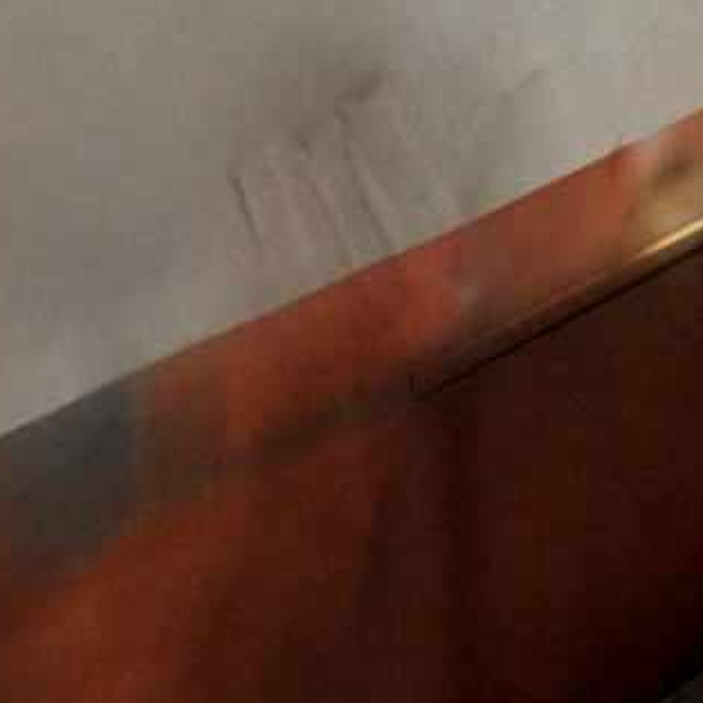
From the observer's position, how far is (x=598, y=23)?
3.350 metres

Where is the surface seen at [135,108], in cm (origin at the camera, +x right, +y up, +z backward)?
(-23.7, 26.6, -284.9)

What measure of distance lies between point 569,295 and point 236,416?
0.577 meters

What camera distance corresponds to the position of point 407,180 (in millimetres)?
3198

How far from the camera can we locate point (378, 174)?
3.157 metres

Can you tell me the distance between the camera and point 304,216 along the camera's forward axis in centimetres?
309.3

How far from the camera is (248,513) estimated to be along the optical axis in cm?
320.5

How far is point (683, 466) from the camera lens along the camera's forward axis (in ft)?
12.580

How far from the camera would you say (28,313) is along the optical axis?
2.845m

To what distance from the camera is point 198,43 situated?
288.0 centimetres

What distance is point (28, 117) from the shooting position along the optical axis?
2.749 metres

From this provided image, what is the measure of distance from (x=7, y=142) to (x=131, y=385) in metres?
0.376

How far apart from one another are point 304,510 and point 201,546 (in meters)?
0.168

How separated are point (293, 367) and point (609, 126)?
1.930 ft

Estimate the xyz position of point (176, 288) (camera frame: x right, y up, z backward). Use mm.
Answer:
(-201, 72, -2987)

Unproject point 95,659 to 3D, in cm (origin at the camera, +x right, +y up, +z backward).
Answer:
(-30.2, -36.2, -310.7)

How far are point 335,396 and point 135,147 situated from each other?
20.35 inches
